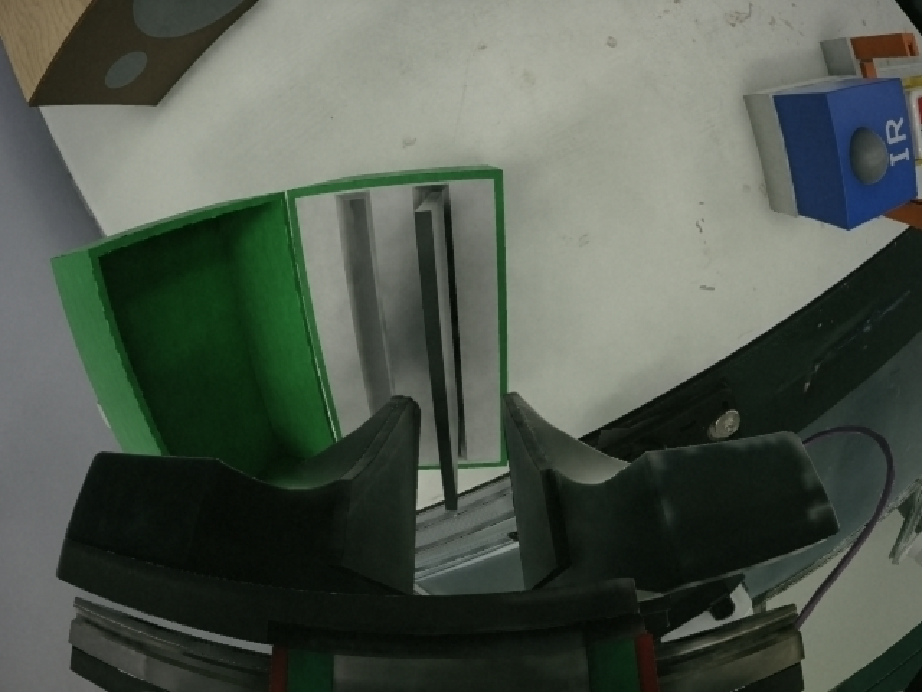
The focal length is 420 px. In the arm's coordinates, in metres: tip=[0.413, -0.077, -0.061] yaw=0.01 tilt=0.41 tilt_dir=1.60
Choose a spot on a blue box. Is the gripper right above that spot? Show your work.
Blue box: at (860, 108)
Where the gripper would land: (456, 344)
Offset right in the picture: about 0.229 m
Offset up in the picture: about 0.127 m
Picture right, in the arm's axes = (cos(yaw), sin(yaw)) = (cos(0.01), sin(0.01)) = (1.000, 0.010)
Picture up, in the arm's axes = (-sin(yaw), cos(yaw)) = (-0.010, 1.000)
Move = offset right * picture right + offset up * picture up = 0.229 * (1.000, 0.010) + 0.127 * (-0.010, 1.000) = (0.228, 0.129) m
New position = tip + move = (0.413, -0.077) + (0.228, 0.129) = (0.641, 0.052) m
Length of the move = sqrt(0.228^2 + 0.129^2) = 0.262 m
Lined up (within 0.02 m)? 0.262 >= 0.02, so no
